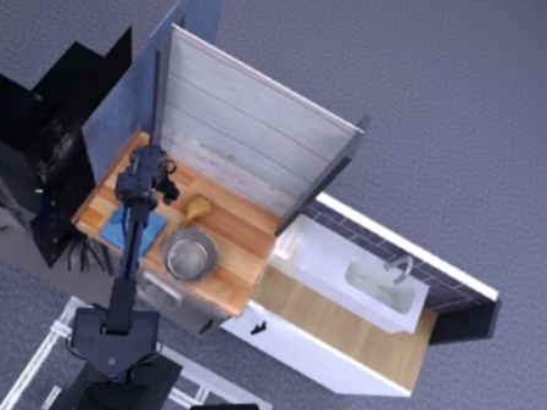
[request] What is the distance between the camera and the drumstick @ (202, 208)?
[reply] Roughly 1.03 metres.
[request] Which is the more faraway one, the point at (484, 83) or the metal bowl @ (196, 248)?
[reply] The point at (484, 83).
[request] Checking: how far is the drumstick @ (202, 208) from the metal bowl @ (196, 248)?
[reply] Roughly 0.09 metres.
[request] Check whether the distance from the camera to the point at (500, 353) exceeds 3.5 metres. (Y/N)
[reply] N.
[request] Which is nearer in depth, the point at (49, 37) or the point at (402, 84)?
[reply] The point at (49, 37).
[request] Quick check: how far is the point at (402, 84) from the point at (102, 325)?
[reply] Roughly 1.90 metres.
[request] What is the depth value of the point at (210, 196)?
[reply] Roughly 1.08 metres.
